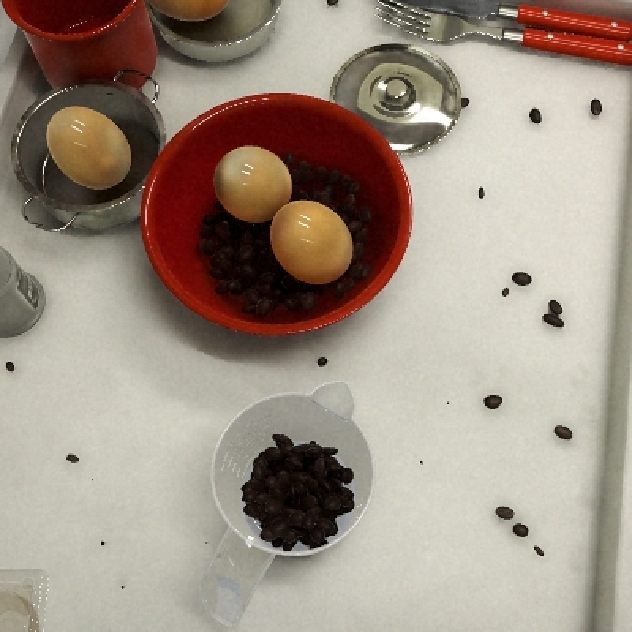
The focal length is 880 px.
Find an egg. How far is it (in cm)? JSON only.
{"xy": [106, 165], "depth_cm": 55.3}
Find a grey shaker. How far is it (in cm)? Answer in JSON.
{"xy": [15, 296], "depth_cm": 52.8}
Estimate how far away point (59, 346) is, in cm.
55.6
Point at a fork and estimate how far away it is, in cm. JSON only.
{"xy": [451, 32], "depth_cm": 64.2}
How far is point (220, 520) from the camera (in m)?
0.52
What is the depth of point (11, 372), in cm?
55.0
